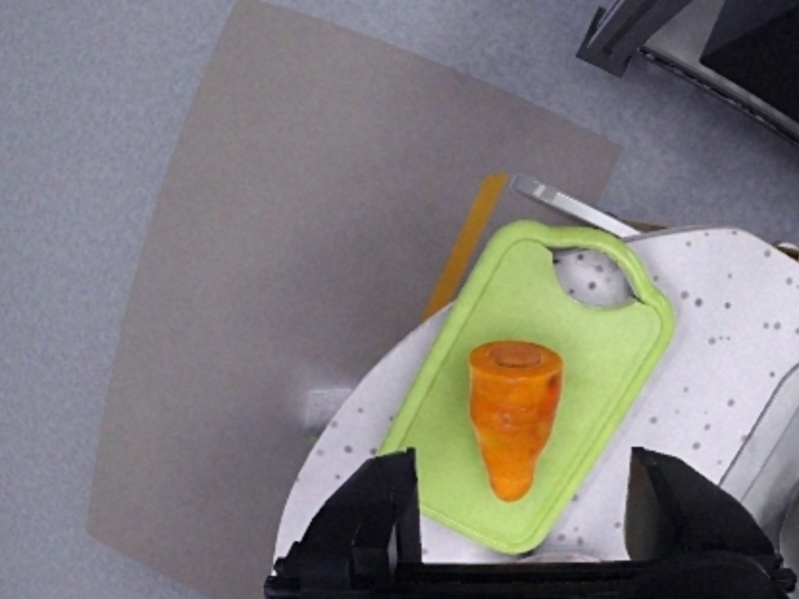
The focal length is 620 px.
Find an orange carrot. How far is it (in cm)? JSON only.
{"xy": [505, 401], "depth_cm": 19.7}
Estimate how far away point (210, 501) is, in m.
0.875
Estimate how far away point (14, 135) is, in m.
0.700
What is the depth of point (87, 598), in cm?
94.5
